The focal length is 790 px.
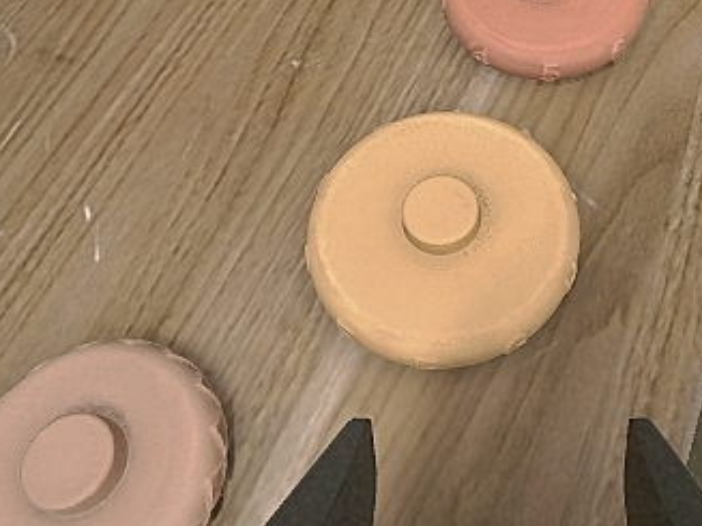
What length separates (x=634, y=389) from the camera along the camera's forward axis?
0.817 feet

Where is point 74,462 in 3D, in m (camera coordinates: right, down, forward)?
(-0.073, 0.052, 0.249)

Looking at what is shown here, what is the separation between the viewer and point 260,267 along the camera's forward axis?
290 millimetres

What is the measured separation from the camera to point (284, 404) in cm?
27.0

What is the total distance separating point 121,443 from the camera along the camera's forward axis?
0.25m

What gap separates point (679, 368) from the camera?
9.77 inches

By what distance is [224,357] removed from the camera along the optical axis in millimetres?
280

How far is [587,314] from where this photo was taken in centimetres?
26.1

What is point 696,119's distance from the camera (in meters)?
0.28

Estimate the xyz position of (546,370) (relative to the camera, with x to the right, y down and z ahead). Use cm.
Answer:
(6.5, 3.4, 25.7)

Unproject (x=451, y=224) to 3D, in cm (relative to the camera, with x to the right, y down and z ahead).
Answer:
(3.3, -1.3, 25.3)

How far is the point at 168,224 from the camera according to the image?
0.996 ft
